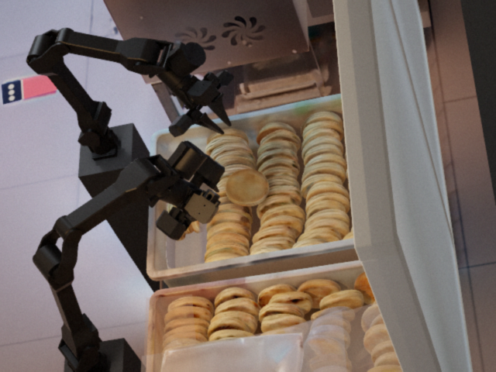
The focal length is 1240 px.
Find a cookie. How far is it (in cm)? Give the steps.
Location: (335, 236)
Endpoints: (302, 234), (340, 234)
Size in pixels = 340 - 302 = 38 px
Real size ≈ 8.2 cm
Distance = focal length · real size / size in pixels = 1240 · 8.2 / 38 = 267.6 cm
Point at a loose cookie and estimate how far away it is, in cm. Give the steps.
Location: (242, 191)
Endpoints: (225, 187), (269, 187)
Size in pixels = 269 - 225 = 44 px
Real size ≈ 9.8 cm
Distance = focal length · real size / size in pixels = 1240 · 9.8 / 44 = 276.2 cm
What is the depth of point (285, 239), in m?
2.71
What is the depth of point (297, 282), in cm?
263.0
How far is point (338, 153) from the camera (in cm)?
281.6
